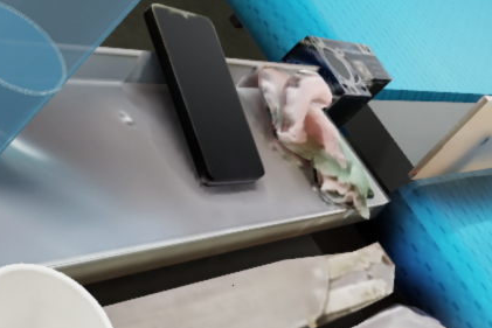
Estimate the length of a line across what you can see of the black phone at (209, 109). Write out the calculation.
Physical size ≈ 15.3 cm
Edges: (174, 8), (235, 184)
Size in pixels = √((235 − 174)² + (184 − 8)²) = 186 px
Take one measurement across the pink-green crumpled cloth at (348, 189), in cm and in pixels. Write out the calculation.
Physical size ≈ 7.2 cm
Edges: (323, 153), (369, 218)
Size in pixels = √((369 − 323)² + (218 − 153)²) = 80 px
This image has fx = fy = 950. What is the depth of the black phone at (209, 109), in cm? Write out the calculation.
Depth = focal length × physical size / size in pixels = 950 × 15.3 / 186 = 78.1 cm
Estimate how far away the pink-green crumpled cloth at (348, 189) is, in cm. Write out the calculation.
Depth = focal length × physical size / size in pixels = 950 × 7.2 / 80 = 85.5 cm
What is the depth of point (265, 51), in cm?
124.5
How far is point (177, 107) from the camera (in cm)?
71.2
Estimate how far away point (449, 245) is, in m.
0.958
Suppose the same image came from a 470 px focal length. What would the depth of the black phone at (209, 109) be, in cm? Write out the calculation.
Depth = focal length × physical size / size in pixels = 470 × 15.3 / 186 = 38.7 cm
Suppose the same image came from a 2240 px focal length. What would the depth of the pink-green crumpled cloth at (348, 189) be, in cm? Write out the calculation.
Depth = focal length × physical size / size in pixels = 2240 × 7.2 / 80 = 201.6 cm
